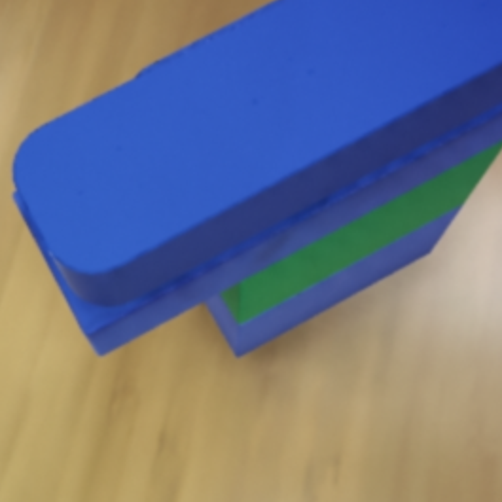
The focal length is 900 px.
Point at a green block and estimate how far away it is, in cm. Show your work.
Position in the image: (410, 207)
Endpoints: (229, 309), (486, 170)
Size in the image = sqrt((486 - 229)^2 + (309 - 170)^2) = 292 px
True size ≈ 6.4 cm
Distance from the camera = focal length * true size / size in the image = 900 * 6.4 / 292 = 19.7 cm
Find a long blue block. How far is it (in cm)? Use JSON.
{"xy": [345, 131], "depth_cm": 14.2}
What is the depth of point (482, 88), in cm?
15.0
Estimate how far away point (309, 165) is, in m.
0.142
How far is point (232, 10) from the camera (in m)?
0.284
